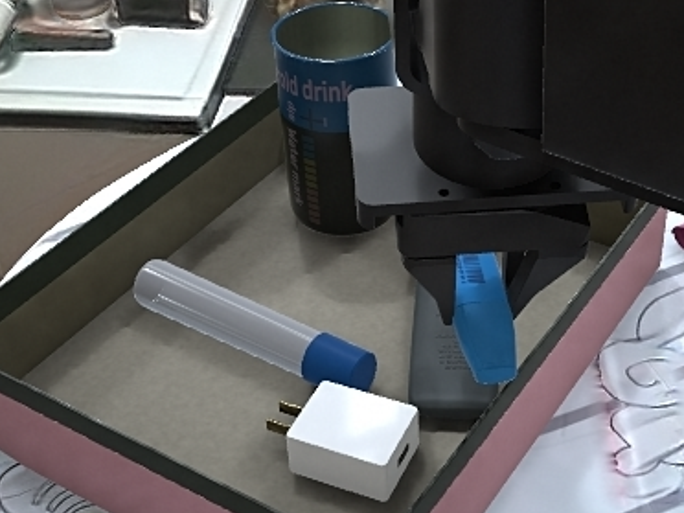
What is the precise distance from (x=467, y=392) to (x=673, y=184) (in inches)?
11.50

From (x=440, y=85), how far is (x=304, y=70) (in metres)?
0.286

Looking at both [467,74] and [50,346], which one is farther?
[50,346]

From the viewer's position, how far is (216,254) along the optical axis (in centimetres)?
68.8

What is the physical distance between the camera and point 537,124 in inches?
13.21

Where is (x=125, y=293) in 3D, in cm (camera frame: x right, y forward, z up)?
(-11.7, 66.5, -2.0)

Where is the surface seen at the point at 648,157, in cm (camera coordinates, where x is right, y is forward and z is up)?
(7.4, 29.7, 2.4)

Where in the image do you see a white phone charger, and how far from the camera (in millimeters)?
(372, 445), 535 millimeters

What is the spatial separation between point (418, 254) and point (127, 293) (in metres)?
0.257

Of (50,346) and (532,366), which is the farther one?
(50,346)

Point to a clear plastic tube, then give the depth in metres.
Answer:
[186,296], 0.623 metres

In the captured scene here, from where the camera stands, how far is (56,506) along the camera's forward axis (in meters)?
0.552

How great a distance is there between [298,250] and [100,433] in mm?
206

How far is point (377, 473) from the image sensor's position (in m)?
0.530

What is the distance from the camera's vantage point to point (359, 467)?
53.3cm

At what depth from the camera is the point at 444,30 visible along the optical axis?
341 mm

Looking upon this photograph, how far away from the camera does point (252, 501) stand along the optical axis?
18.54 inches

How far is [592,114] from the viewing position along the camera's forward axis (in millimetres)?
306

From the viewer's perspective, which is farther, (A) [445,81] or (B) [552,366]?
(B) [552,366]
